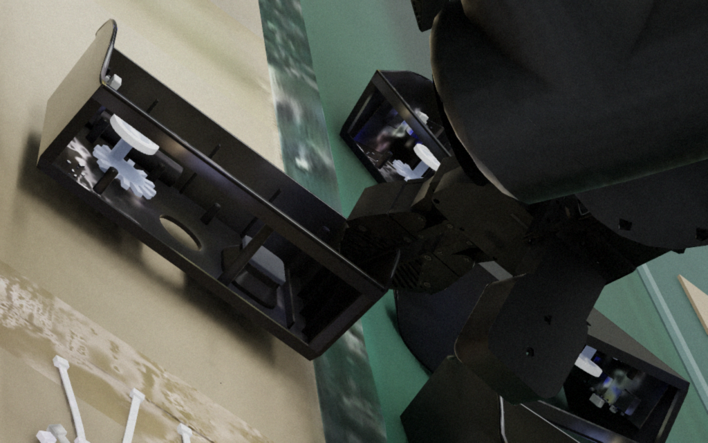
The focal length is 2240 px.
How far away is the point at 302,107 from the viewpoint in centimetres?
176.1

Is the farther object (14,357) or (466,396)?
(466,396)

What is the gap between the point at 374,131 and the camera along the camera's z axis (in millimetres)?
1808

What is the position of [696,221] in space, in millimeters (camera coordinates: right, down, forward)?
(126, 0, 826)

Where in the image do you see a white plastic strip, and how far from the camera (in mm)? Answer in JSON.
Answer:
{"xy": [136, 397], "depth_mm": 1073}

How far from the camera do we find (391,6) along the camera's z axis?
2407mm

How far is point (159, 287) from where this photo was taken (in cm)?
122.0

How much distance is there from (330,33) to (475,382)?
2.787 ft

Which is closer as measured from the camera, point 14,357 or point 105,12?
point 14,357

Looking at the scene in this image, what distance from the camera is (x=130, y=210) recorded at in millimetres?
1221

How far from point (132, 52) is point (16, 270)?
0.469 meters

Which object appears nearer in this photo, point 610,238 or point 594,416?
point 610,238

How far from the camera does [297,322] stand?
49.81 inches

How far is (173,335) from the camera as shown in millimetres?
1177

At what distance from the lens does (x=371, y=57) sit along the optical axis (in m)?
2.126

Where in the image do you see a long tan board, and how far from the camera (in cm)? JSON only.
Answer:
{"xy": [702, 309], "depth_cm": 221.7}

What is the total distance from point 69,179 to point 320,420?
7.50 inches

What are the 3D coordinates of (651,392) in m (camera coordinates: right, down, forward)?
(0.208, 0.119, 1.564)

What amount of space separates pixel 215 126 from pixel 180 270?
92 mm
